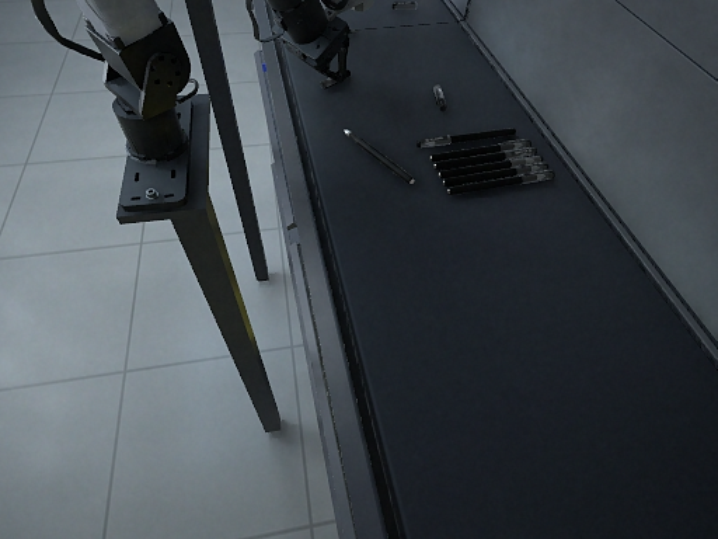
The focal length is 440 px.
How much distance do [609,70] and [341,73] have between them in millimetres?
357

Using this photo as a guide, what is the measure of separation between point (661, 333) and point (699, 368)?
0.141 ft

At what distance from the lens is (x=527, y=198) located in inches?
21.61

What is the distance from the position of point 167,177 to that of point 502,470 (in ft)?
1.490

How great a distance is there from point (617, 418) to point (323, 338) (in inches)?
10.88

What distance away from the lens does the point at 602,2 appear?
1.669 ft

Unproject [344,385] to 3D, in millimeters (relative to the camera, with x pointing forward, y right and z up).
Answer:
(401, -13, -106)

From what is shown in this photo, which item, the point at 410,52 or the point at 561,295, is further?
the point at 410,52

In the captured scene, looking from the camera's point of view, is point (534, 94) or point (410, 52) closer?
point (534, 94)

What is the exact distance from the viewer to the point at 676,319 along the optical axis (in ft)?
1.479

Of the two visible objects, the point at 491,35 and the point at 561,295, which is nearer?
the point at 561,295

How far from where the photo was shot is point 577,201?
54.9cm

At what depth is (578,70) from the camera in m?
0.563

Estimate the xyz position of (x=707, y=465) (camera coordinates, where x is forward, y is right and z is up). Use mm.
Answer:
(367, 292, -164)

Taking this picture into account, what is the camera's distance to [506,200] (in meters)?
0.546

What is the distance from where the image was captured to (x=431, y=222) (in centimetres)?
51.9

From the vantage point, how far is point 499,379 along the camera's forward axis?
15.97 inches
